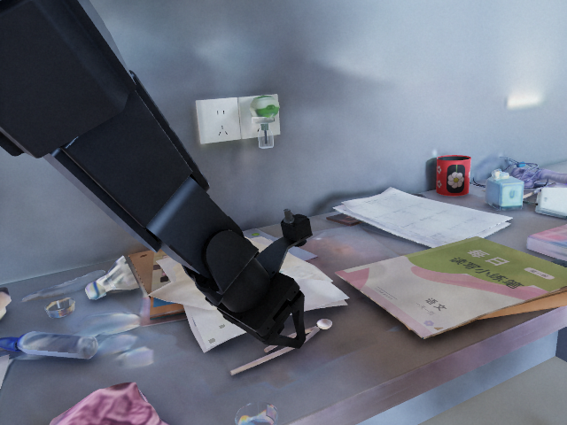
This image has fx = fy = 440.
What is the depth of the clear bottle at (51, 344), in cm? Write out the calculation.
Physical size: about 10.6 cm
Opposite edges: (16, 341), (98, 348)
Size in pixels = sqrt((98 - 16)^2 + (348 - 341)^2) = 82 px
Distance from the camera = focal length * physical size / size in pixels = 440 * 10.6 / 82 = 56.9 cm
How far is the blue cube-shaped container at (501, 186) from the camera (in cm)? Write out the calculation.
Physical size: about 8.9 cm
Opposite edges: (502, 210), (506, 172)
Size in pixels = sqrt((506 - 502)^2 + (210 - 172)^2) = 38 px
Distance from the camera = focal length * physical size / size in pixels = 440 * 8.9 / 38 = 103.1 cm
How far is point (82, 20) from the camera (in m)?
0.234
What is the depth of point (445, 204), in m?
1.013
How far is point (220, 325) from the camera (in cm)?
56.3
